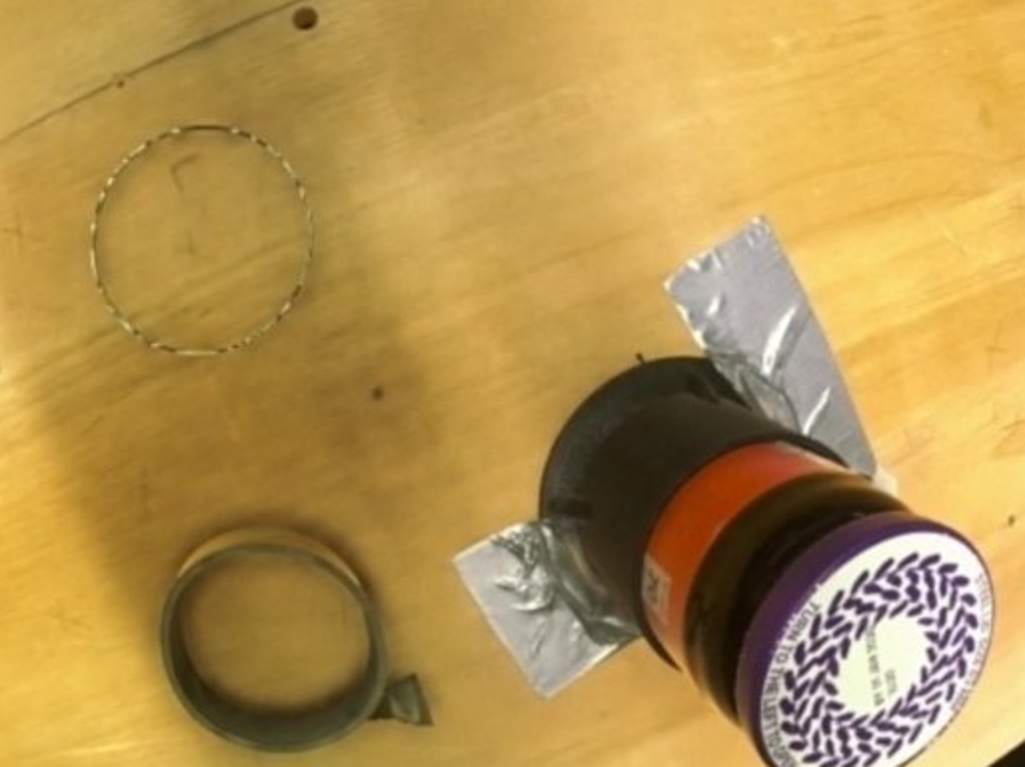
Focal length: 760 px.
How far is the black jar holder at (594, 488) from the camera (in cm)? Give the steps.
Real size ≈ 7.5 cm
Opposite edges: (599, 576), (743, 400)
Size in pixels = √((743 − 599)² + (576 − 400)²) = 227 px
Distance = focal length × real size / size in pixels = 760 × 7.5 / 227 = 25.1 cm
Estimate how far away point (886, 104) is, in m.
0.252
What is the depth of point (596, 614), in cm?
27.0
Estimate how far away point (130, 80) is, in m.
0.237
